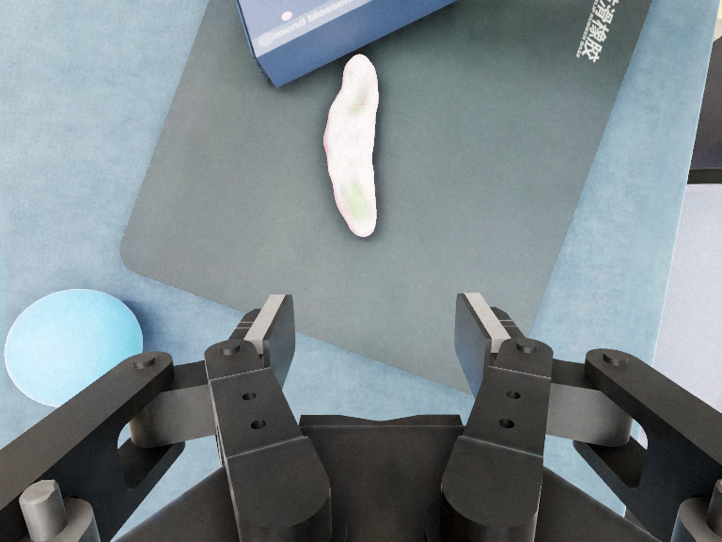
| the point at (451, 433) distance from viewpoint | 8 cm |
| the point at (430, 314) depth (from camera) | 27 cm |
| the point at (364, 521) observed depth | 6 cm |
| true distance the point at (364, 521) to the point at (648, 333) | 27 cm |
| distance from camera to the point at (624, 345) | 27 cm |
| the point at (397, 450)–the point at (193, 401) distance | 5 cm |
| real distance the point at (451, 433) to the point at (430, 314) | 19 cm |
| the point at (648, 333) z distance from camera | 27 cm |
